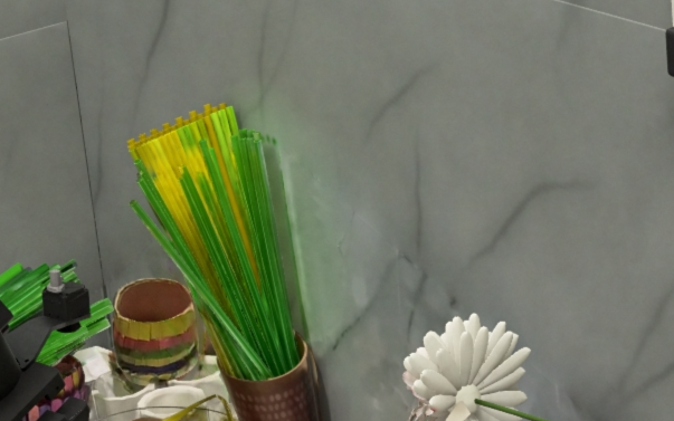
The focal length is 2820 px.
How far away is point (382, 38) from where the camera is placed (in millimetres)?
1963

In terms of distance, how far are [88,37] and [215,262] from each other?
0.320 meters

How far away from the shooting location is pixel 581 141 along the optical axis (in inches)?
70.84

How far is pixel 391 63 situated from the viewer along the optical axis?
196.2 cm

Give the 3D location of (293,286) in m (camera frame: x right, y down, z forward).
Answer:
(-0.033, 0.058, 2.167)

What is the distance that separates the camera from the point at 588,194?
180.9 centimetres

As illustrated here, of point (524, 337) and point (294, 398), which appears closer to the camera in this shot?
point (524, 337)

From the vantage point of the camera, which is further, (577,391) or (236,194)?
(236,194)

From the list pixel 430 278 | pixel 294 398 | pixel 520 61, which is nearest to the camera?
pixel 520 61

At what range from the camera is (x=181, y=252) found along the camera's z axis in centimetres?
207.0

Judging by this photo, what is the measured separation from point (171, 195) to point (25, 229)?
12.58 inches

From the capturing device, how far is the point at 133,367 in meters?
2.267

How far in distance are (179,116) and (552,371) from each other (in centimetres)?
47.8

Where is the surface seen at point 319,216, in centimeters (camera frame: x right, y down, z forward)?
(-1.3, 0.4, 210.4)

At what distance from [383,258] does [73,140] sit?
45.0 cm

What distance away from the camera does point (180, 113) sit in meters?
2.244

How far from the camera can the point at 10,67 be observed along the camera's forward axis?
234.8 cm
